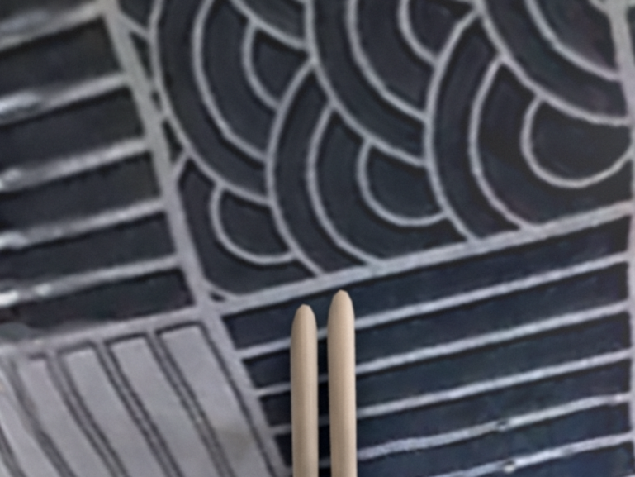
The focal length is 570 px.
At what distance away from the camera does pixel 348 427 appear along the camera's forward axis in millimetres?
110

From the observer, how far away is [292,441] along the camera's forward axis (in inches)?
4.45

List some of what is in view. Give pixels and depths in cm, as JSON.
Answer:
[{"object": "beige chopstick", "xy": [307, 321], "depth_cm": 10.4}]

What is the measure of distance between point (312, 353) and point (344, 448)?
0.022 meters

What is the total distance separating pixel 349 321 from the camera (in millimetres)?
105

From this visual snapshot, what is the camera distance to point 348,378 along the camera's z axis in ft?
0.352

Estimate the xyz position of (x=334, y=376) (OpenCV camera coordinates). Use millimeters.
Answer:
(3, 26, 108)

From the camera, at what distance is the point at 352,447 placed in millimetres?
112

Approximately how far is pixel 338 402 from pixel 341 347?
12 millimetres

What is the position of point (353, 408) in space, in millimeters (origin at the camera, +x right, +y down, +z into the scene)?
(7, 33, 110)

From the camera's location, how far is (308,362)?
10.6cm

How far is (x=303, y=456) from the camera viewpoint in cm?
11.2

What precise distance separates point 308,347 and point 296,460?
26 mm

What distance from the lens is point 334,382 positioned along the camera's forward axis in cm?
10.8
